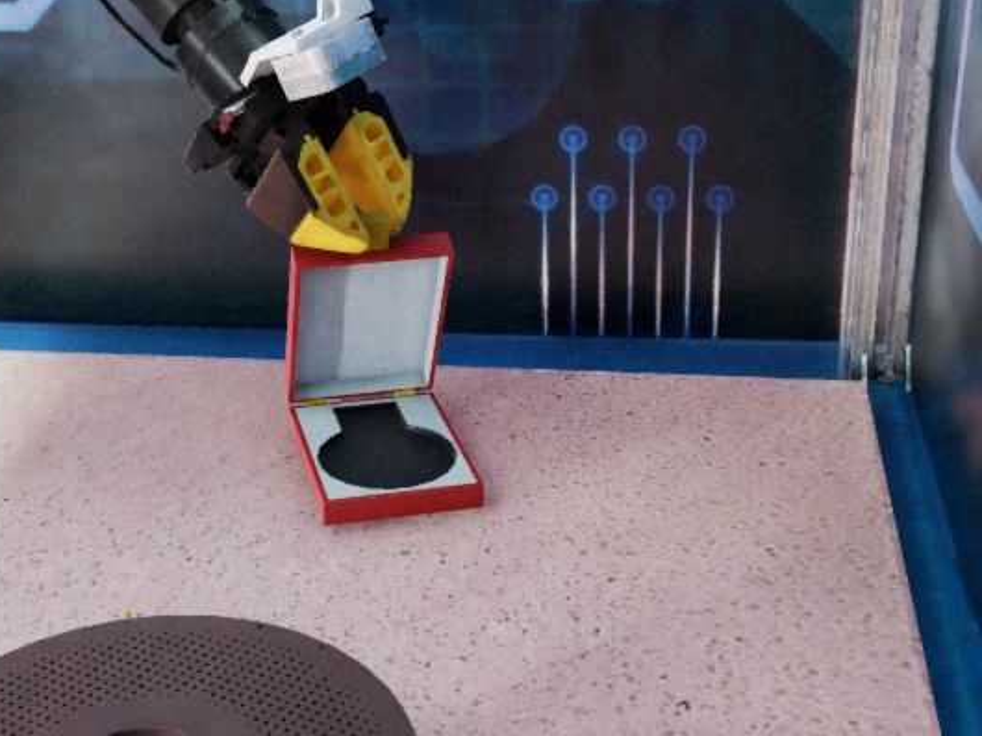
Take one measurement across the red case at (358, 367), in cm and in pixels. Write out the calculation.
Physical span ≈ 8.8 cm
Opposite edges: (285, 377), (437, 358)
Apparent span = √((437 - 285)² + (377 - 358)²) = 153 px
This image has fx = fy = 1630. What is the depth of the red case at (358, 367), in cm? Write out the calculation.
Depth = focal length · physical span / apparent span = 1630 · 8.8 / 153 = 93.8 cm
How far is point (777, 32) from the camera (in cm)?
97.2
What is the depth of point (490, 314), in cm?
108.2
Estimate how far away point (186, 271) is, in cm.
110.4
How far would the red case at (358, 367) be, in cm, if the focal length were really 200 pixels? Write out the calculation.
Depth = focal length · physical span / apparent span = 200 · 8.8 / 153 = 11.5 cm
